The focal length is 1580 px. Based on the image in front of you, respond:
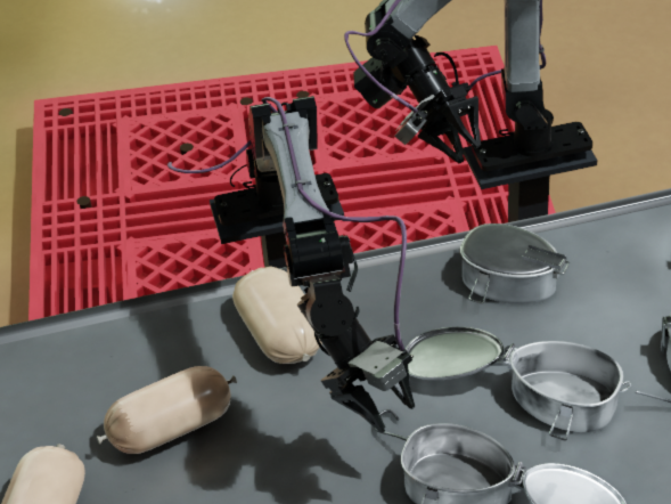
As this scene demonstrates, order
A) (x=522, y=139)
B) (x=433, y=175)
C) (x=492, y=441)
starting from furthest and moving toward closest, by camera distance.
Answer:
(x=433, y=175) → (x=522, y=139) → (x=492, y=441)

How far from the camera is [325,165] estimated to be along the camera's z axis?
12.523ft

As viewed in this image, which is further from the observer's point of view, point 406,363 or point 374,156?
point 374,156

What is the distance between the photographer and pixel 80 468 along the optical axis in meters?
2.23

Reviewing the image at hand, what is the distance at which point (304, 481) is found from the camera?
7.394ft

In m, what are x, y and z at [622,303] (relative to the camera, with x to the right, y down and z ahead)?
(0.453, 0.082, 2.491)

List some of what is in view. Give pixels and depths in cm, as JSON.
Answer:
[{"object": "open metal container", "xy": [453, 473], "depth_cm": 224.2}]

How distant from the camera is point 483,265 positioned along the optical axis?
8.113ft

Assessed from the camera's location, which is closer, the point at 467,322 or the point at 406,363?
the point at 406,363

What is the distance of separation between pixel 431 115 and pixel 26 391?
76.2 centimetres

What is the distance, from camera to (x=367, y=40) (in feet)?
8.22

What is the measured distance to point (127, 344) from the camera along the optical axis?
2473 millimetres

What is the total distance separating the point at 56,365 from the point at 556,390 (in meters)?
0.76

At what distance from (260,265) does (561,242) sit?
1108 millimetres

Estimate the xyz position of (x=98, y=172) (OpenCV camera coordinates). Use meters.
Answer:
(-0.572, -0.191, 3.846)

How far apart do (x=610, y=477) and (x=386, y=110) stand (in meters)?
1.89

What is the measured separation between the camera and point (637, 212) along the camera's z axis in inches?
104.43

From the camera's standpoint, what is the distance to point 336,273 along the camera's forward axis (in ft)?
6.92
